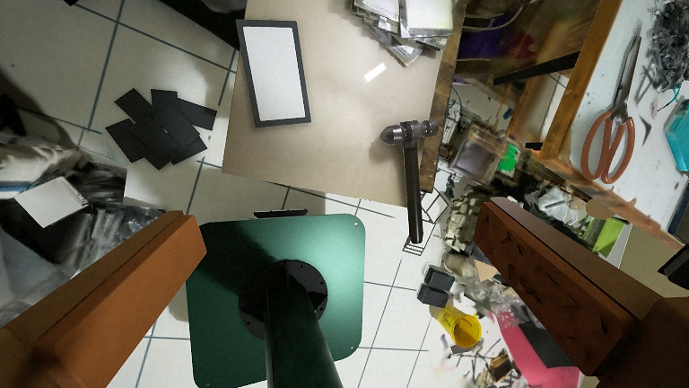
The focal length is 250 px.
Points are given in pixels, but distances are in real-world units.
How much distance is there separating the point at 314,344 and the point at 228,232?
35.2cm

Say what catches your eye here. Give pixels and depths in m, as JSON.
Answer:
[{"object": "black panel", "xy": [161, 102], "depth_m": 0.748}, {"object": "orange handled scissors", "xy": [616, 113], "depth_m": 0.336}, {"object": "silvery grey panel", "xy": [441, 40], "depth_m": 0.332}, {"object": "rectangular panel", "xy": [276, 73], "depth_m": 0.290}]

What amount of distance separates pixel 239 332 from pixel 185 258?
0.785m

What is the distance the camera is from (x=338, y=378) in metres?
0.438

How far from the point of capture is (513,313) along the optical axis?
1.038 metres

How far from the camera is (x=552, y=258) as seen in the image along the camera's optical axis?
0.043 m

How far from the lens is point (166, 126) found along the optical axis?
0.758m

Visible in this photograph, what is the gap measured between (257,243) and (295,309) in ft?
0.671

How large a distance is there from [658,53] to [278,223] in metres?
0.758

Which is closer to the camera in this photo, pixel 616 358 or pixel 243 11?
pixel 616 358

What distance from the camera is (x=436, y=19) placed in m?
0.318

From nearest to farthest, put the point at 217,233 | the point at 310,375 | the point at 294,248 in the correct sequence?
1. the point at 310,375
2. the point at 217,233
3. the point at 294,248

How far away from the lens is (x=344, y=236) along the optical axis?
0.761 metres

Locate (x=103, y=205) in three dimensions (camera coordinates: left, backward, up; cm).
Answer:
(67.5, -69.4, -3.1)

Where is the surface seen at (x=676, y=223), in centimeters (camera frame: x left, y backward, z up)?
(-59.2, -44.1, -5.2)

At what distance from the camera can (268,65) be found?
0.937ft

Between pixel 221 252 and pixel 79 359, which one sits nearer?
pixel 79 359

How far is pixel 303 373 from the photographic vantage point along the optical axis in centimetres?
41.5
